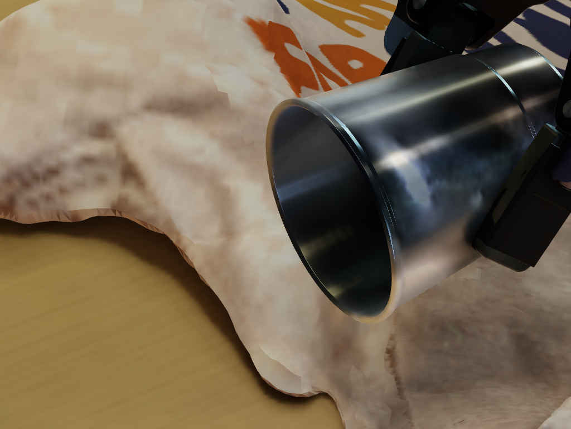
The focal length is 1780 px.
**Question:** What's the distance to the steel cup near (427, 161) from the camera position? Use centimetres. Reply in plain English.
**Answer:** It's roughly 45.8 cm from the lens.

**Question:** Determine the distance from the steel cup near (427, 161) to the spot at (218, 245). Use centimetres. Reply in plain English.
**Answer:** roughly 11.5 cm

**Question:** Between the spot at (149, 186) and the spot at (545, 28), which is at greater depth? Reply in plain English.
**Answer:** The spot at (545, 28) is the more distant one.

**Question:** Say the depth of the spot at (218, 245). Use centimetres. Reply in plain English.
**Answer:** About 55.4 cm.

**Question:** Please tell me whether the spot at (193, 4) or the spot at (559, 174) is farther from the camera. Reply in plain English.
**Answer:** The spot at (193, 4), I'd say.

**Question:** What is the direct line distance between the spot at (149, 186) and the spot at (193, 4)? Use centimetres. Reply in plain English.
**Answer:** 8.1 cm or so.

**Question:** What's the depth of the spot at (11, 363) in this frame? Use centimetres. Reply in plain English.
**Answer:** Its depth is about 54.5 cm.

**Question:** Where along the depth axis is the spot at (5, 245), counting from the camera? Use centimetres. Reply in plain English.
**Answer:** The camera is 59.4 cm from the spot at (5, 245).

